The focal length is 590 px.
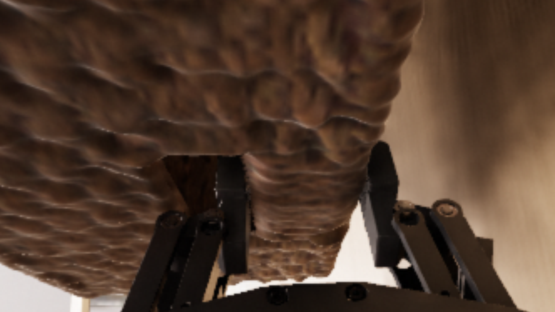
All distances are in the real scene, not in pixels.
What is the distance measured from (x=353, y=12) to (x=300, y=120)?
0.033 metres

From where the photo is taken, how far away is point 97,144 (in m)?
0.122

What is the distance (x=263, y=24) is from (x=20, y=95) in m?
0.045

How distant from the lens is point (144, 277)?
0.425 feet

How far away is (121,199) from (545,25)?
166mm

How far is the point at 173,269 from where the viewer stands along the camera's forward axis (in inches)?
5.89

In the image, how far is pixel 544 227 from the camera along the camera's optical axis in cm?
20.9

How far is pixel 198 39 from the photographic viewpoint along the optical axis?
0.293 ft

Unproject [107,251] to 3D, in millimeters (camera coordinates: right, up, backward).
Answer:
(-57, -32, -199)

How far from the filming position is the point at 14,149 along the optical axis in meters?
0.119

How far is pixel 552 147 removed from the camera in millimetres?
209

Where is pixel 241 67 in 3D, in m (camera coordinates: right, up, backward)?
(-0.006, 0.014, -0.096)

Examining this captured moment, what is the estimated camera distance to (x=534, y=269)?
0.211 metres

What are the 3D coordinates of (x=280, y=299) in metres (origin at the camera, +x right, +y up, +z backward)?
(0.001, -0.029, -0.119)

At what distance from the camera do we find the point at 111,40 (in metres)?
0.089

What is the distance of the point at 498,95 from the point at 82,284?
0.187 meters
